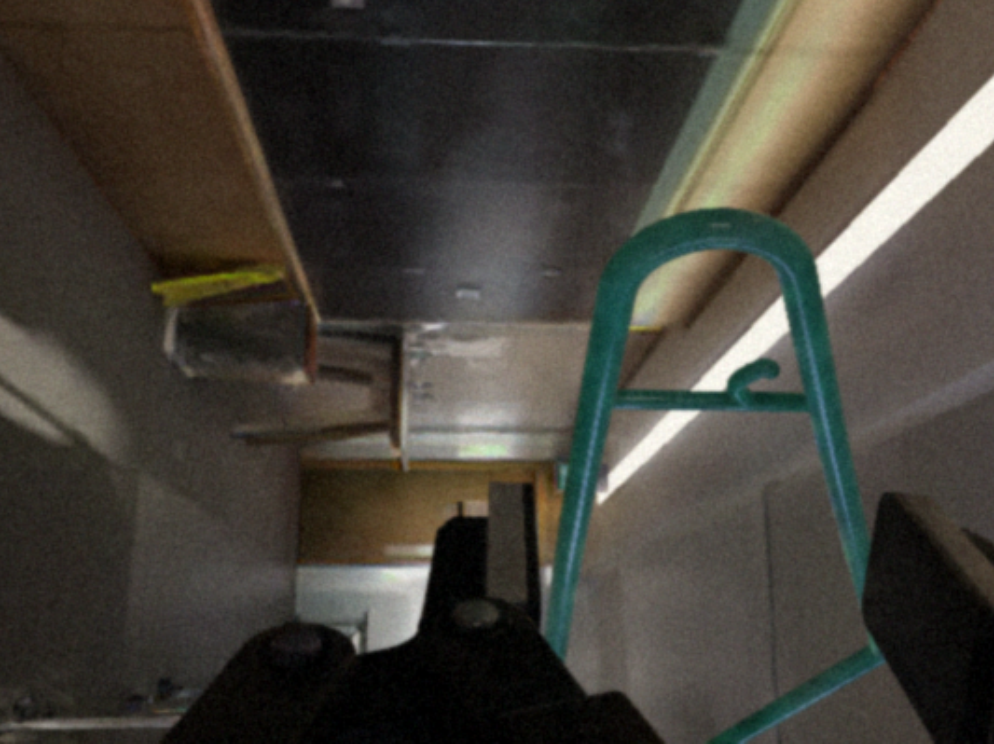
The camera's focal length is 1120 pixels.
The side of the gripper that the spot at pixel (754, 718) is on is the right.
The TCP must translate sideways to align with the spot at pixel (814, 687), by 8.6 cm right.
The forward offset of the spot at pixel (814, 687) from the gripper's fingertips along the approach axis is 20.8 cm.
For the fingertips to be even with the spot at pixel (754, 718), the arm must advance 22.8 cm.
